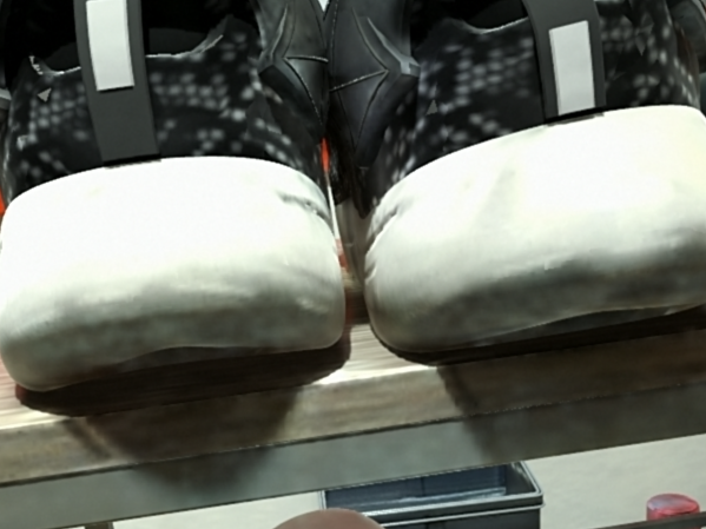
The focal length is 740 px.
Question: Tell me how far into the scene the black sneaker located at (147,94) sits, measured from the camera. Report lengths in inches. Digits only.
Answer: 5.5

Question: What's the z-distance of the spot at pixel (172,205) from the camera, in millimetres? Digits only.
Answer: 135

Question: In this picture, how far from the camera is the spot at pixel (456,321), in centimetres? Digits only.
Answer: 14.5

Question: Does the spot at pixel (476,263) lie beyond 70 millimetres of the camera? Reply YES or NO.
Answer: YES

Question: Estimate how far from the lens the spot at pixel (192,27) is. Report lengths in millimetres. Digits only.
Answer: 149

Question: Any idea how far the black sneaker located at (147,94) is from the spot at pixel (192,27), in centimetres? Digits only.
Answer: 1.9

